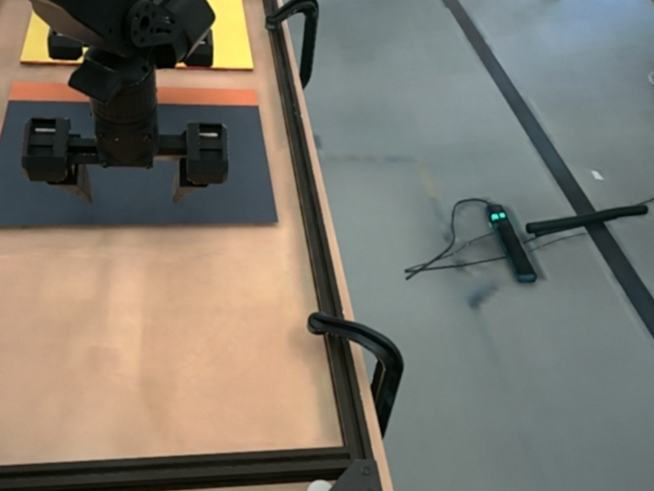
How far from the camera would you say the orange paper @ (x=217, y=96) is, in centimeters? approx. 99.7 cm
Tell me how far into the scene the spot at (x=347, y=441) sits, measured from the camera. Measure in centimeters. approx. 62.0 cm
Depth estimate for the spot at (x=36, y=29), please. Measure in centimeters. approx. 106.3 cm
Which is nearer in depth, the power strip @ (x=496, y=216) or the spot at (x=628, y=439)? the spot at (x=628, y=439)
